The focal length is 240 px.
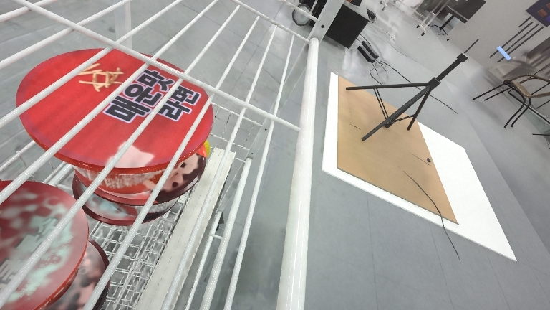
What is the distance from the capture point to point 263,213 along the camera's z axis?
860 mm

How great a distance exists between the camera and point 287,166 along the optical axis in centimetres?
104.8

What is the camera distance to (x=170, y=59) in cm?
113.2

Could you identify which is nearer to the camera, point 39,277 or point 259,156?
point 39,277

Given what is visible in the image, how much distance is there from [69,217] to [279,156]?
976 mm

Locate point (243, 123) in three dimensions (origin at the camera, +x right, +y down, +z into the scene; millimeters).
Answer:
(-146, -143, 1085)

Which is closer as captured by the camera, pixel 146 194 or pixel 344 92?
pixel 146 194

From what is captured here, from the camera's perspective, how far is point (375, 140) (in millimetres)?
1467

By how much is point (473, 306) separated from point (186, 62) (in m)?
1.72

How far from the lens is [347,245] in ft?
3.06

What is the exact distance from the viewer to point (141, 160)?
0.15m

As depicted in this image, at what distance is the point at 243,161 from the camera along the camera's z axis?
0.48 meters

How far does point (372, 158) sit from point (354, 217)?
43.6 cm

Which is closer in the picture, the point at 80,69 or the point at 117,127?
the point at 80,69

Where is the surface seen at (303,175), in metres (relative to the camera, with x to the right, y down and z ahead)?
(0.018, 0.013, 0.150)

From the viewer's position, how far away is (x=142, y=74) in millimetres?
200

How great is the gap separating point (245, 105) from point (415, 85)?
5.117ft
